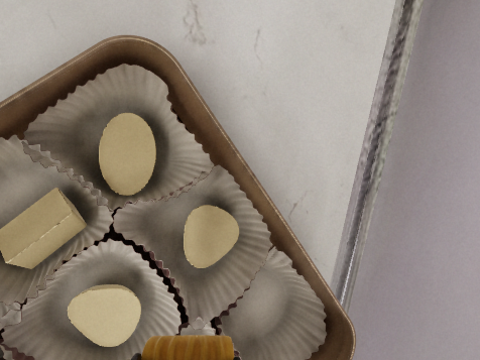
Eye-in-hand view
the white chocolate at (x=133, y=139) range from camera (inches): 6.2
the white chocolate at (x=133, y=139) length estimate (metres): 0.041
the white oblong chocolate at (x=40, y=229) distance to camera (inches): 5.6
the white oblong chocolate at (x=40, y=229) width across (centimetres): 2.4
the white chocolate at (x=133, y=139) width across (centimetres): 2.8
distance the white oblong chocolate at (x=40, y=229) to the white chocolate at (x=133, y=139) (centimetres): 6.1
